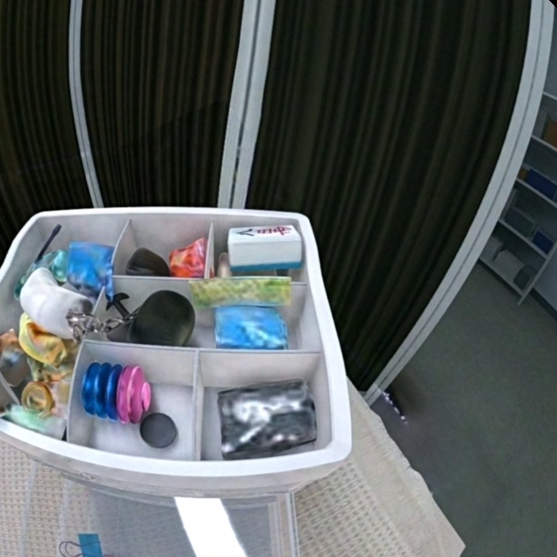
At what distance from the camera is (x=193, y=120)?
21.45 inches

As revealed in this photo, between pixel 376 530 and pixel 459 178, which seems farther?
pixel 459 178

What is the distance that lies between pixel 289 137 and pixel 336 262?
0.321m

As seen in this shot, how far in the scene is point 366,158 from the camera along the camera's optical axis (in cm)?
54.8

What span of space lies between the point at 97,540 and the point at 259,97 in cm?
75.6

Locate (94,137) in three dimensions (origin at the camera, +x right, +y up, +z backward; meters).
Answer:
(-0.514, 0.407, -0.599)

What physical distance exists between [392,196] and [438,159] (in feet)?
0.459

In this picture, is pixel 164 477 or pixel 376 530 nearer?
pixel 164 477

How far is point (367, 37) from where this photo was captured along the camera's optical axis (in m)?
0.400

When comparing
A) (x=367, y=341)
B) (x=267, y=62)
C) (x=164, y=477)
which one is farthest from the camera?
(x=367, y=341)

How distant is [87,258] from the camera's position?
13.8 cm

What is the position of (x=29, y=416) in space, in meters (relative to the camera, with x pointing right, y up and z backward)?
(-0.117, -0.066, -0.083)

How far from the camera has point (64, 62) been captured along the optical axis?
42.6 cm

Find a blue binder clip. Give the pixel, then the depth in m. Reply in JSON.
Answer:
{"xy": [89, 549], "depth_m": 0.103}

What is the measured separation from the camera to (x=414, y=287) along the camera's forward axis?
0.683m

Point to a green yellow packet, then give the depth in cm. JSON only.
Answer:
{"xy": [220, 289], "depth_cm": 14.9}

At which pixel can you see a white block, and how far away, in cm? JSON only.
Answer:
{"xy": [246, 244], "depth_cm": 15.5}

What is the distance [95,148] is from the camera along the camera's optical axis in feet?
2.048

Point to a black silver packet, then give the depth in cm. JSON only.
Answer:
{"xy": [241, 420], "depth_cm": 11.8}

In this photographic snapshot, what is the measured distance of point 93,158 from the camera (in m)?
0.651

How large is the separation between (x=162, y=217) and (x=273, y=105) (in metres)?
0.518
